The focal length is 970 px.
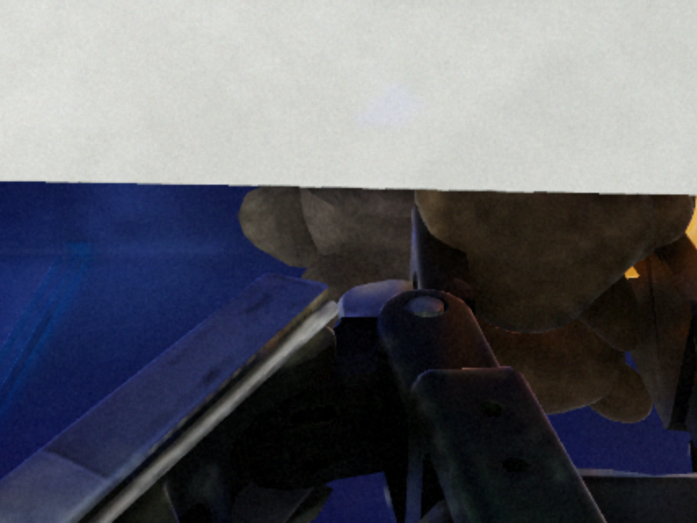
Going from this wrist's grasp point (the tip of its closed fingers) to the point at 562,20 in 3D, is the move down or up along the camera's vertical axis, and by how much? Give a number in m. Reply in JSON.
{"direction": "up", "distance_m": 0.017}

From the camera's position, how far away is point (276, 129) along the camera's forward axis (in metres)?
0.074

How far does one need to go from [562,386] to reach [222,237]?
119mm

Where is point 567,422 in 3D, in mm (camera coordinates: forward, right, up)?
(202, 46, -34)

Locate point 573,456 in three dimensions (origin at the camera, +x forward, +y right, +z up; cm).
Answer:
(19.5, 4.5, -3.9)

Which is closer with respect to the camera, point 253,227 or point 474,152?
point 474,152

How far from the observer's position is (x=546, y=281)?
143 mm

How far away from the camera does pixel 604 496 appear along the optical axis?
96 millimetres

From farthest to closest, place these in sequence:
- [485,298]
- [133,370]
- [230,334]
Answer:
[133,370]
[485,298]
[230,334]

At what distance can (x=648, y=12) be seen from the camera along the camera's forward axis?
7.0 centimetres

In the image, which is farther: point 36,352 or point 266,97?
point 36,352

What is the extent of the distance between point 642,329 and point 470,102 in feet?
0.312

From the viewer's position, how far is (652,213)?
0.475 feet

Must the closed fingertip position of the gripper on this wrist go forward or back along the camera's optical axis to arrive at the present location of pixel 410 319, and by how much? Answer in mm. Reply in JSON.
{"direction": "back", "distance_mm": 50}

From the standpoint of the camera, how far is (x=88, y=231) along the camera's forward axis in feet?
0.861

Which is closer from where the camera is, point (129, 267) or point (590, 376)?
point (590, 376)

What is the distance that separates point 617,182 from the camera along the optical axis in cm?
7.3

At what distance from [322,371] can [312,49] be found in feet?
0.185

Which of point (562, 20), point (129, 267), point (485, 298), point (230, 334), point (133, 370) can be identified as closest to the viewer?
point (562, 20)

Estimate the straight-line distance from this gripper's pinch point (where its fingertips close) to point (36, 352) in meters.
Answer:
0.130

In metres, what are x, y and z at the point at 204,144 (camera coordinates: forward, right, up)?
(0.075, -0.011, 0.009)

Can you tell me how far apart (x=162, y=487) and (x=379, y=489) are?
10.5cm

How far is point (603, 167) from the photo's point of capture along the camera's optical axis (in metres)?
0.073

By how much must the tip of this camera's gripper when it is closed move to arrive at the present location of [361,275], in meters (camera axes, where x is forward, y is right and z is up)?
(0.032, -0.030, -0.004)

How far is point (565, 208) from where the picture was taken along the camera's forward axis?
5.56 inches

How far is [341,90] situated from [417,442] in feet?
0.153
